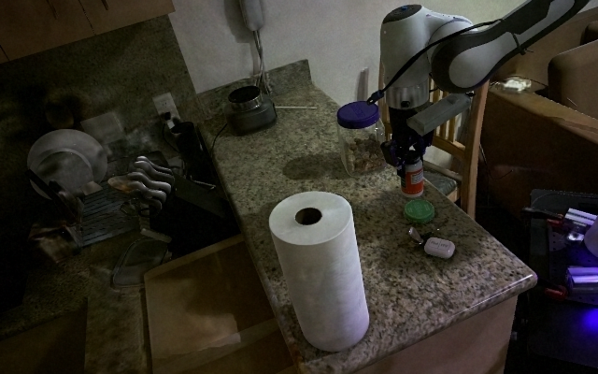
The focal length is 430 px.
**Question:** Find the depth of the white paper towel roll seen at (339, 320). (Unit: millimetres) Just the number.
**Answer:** 737

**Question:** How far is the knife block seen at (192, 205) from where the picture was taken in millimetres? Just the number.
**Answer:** 1153

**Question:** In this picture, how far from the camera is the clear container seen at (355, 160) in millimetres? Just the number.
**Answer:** 1167

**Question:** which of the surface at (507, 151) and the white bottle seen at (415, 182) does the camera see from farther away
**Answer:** surface at (507, 151)

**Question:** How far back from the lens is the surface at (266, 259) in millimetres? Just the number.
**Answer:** 1017

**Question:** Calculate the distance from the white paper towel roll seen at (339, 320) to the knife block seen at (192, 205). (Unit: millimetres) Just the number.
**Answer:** 578

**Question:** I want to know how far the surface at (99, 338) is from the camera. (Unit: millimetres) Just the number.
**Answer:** 1068

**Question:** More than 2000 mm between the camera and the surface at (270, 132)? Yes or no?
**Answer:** No.

